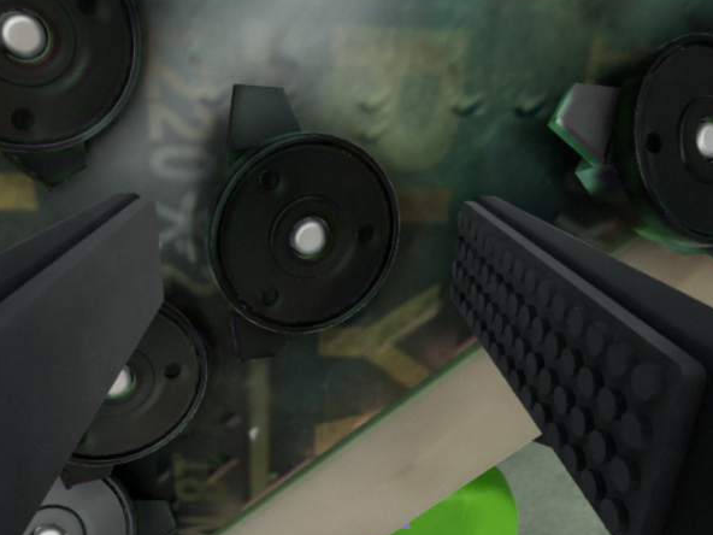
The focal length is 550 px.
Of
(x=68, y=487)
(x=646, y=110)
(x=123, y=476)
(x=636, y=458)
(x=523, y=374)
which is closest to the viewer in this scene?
(x=636, y=458)

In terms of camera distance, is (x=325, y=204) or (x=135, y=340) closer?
(x=135, y=340)

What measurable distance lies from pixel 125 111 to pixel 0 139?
2.6 cm

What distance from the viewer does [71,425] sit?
61mm

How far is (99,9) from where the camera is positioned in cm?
10.6

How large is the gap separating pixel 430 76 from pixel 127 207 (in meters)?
0.073

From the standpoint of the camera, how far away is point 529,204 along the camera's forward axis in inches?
5.39

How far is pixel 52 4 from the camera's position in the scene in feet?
0.327

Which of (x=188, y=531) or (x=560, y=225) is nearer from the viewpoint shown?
(x=560, y=225)

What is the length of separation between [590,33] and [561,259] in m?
0.080

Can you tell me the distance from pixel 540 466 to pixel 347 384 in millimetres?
1055

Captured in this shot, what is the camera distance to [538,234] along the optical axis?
78mm

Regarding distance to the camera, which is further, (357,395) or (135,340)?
(357,395)

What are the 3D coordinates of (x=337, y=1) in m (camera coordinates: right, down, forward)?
(-0.004, -0.057, 0.118)

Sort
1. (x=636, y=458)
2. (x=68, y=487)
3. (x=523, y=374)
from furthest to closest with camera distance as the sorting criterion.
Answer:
(x=68, y=487) > (x=523, y=374) > (x=636, y=458)

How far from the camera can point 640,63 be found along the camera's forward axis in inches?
4.55

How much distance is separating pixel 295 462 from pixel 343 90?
0.102 metres

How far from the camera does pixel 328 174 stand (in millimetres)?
115

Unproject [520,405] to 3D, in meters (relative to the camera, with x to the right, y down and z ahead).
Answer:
(0.045, 0.038, 0.152)

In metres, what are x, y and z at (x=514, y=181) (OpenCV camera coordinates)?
(0.038, -0.021, 0.135)

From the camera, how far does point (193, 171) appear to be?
127 mm

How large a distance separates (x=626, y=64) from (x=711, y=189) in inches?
1.32

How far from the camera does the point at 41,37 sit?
0.331ft
